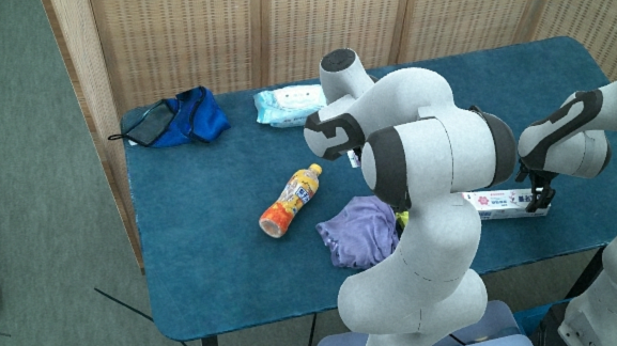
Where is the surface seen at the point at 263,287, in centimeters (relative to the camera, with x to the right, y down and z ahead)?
(-10.1, 25.9, 163.2)

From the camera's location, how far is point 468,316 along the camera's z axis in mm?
1215

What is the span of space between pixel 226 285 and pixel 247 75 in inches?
39.66

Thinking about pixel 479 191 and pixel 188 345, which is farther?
pixel 188 345

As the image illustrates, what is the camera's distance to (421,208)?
100.3 centimetres

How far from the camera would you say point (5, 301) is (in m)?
2.33

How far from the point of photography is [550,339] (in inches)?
66.43

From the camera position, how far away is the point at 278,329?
7.646ft

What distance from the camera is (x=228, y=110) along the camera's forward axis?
1.96 meters

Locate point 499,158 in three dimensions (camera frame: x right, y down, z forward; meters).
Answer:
(0.260, -0.020, 0.989)

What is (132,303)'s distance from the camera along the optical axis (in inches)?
92.76

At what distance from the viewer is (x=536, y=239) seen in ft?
5.76

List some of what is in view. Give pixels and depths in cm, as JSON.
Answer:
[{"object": "orange drink bottle", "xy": [302, 194], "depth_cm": 173.1}]

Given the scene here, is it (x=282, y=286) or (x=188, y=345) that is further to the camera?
(x=188, y=345)

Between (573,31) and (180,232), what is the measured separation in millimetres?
1590

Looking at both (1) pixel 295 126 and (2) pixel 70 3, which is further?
(1) pixel 295 126

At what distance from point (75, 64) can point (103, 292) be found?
0.98m

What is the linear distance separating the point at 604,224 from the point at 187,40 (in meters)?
1.33
